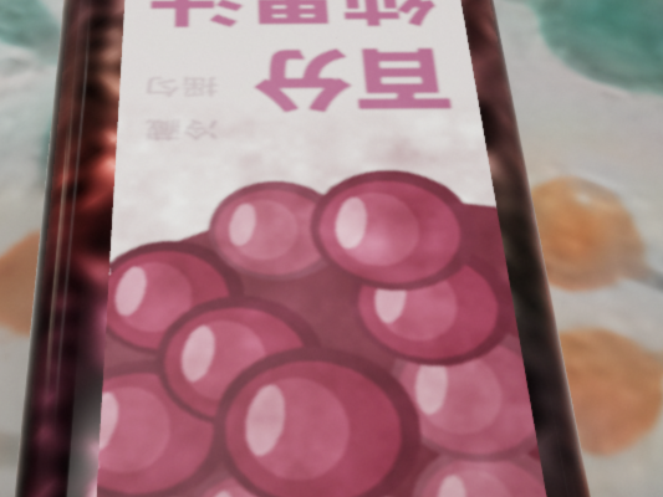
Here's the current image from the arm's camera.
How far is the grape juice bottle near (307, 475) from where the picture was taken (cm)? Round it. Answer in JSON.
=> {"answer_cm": 11}
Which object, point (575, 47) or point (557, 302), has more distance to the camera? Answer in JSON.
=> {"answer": "point (575, 47)"}
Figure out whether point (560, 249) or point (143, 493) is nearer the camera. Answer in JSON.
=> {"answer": "point (143, 493)"}
